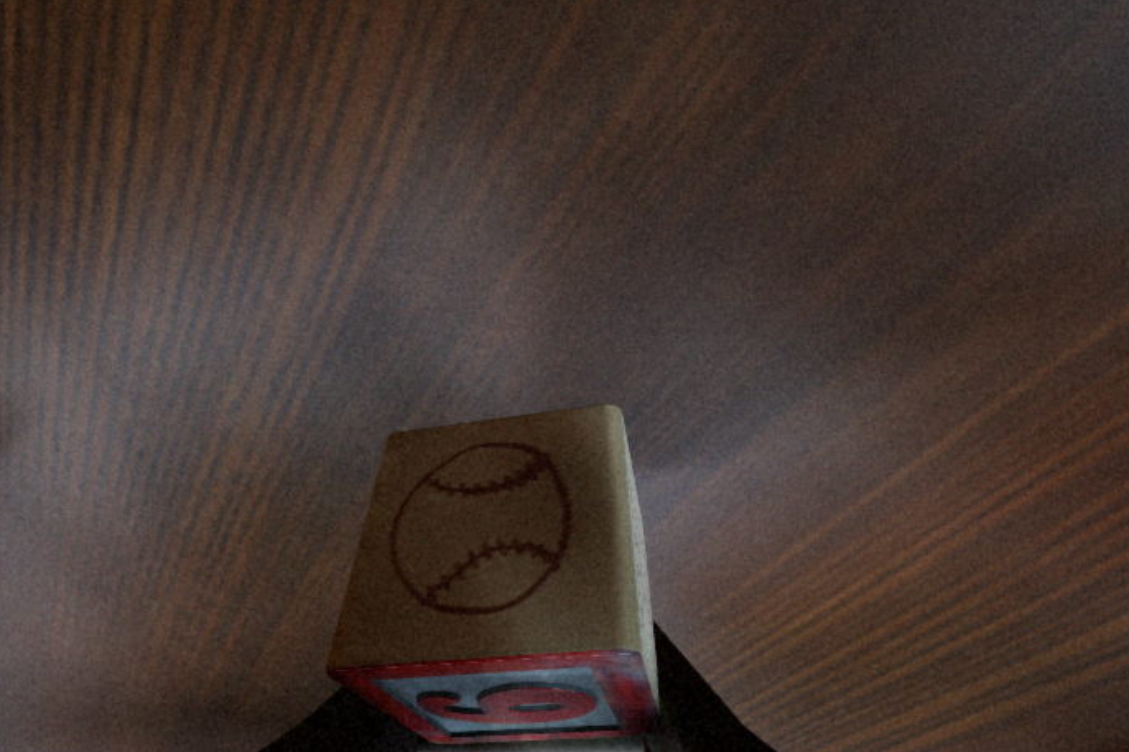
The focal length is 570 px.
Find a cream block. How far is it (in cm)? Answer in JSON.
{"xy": [519, 578], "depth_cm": 5.5}
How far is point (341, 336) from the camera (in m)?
0.105
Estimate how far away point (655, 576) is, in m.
0.153
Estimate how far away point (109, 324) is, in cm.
10.3
